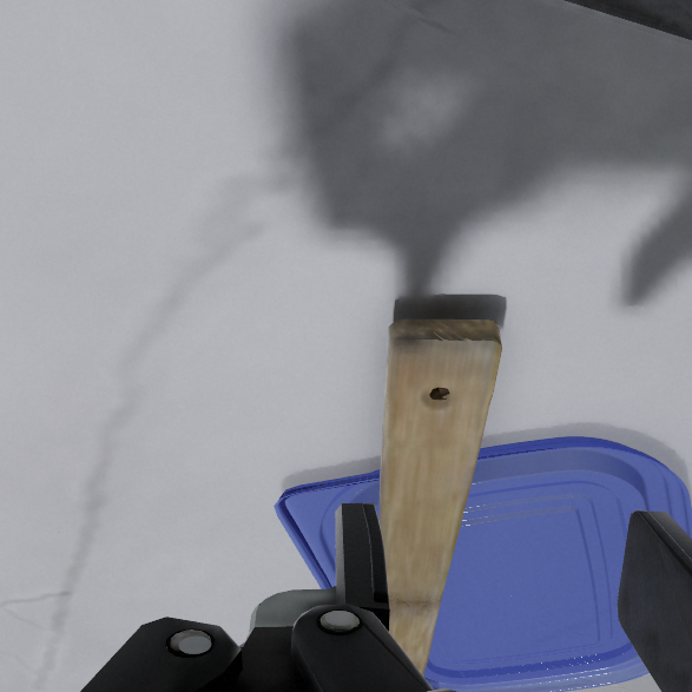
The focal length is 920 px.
Tell me which of the wooden cooking utensil at (416, 454) and the spot at pixel (152, 24) is more distant from the lens. Reply in plain English.
The wooden cooking utensil at (416, 454) sits farther back.
what is distance between the spot at pixel (152, 24) and the wooden cooking utensil at (416, 454)
Reply in plain English.
They're about 12.6 centimeters apart.
what is distance of the spot at pixel (376, 60) to the camera
Reply in plain English.
It's roughly 18.0 centimeters from the lens.
is the spot at pixel (346, 317) more distant from the lens than the spot at pixel (229, 19)
Reply YES or NO.
YES
